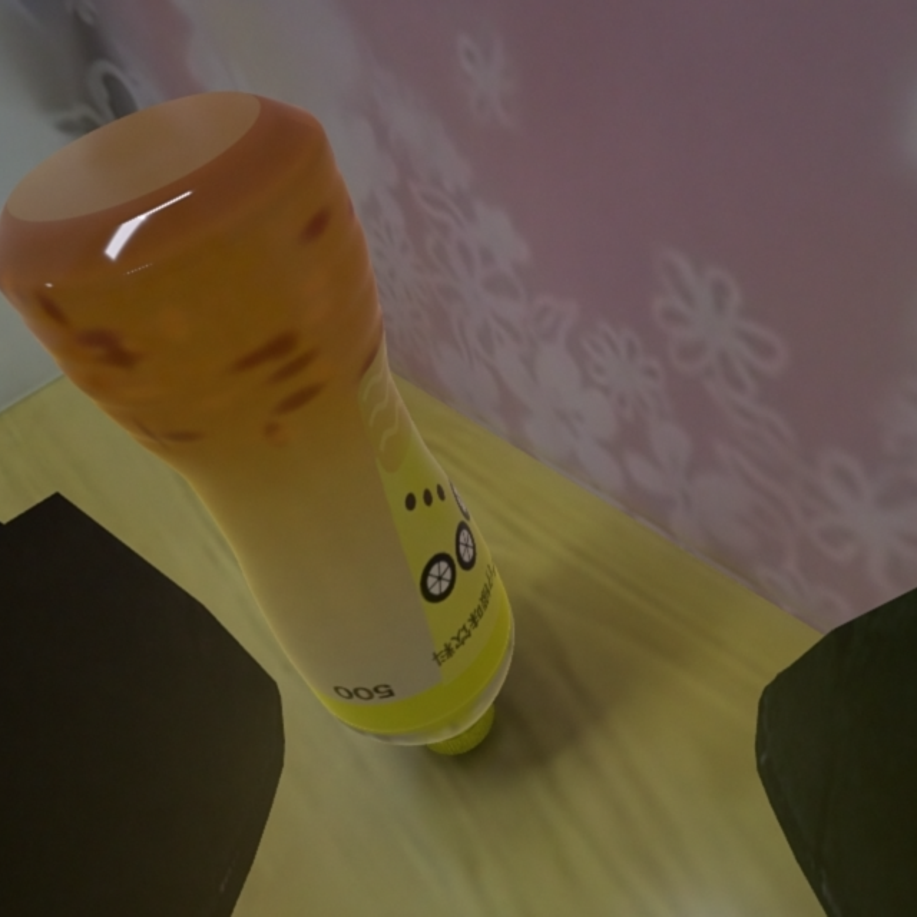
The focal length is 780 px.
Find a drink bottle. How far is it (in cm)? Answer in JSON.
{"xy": [184, 325], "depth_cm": 13.1}
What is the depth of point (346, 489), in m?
0.174
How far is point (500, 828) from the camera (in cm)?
26.2
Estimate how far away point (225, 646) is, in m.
0.073
